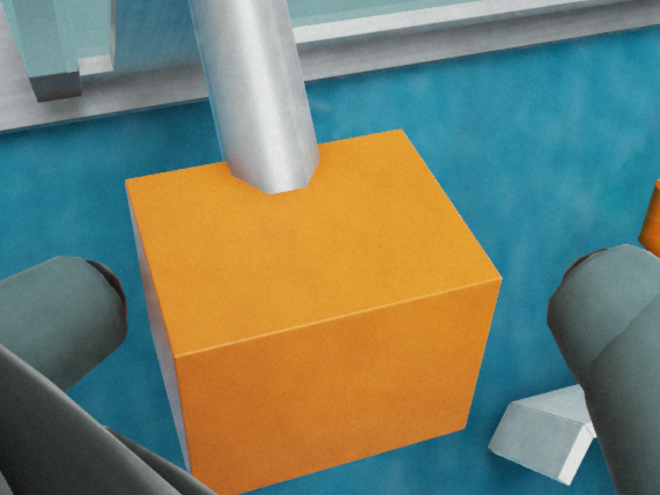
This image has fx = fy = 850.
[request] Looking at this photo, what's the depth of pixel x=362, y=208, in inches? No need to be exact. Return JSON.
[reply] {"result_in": 3}
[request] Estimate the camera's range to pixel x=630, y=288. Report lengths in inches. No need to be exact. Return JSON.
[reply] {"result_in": 4}
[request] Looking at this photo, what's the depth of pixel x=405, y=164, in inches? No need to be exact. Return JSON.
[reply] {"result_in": 4}
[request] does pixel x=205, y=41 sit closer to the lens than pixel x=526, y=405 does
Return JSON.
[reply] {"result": true}
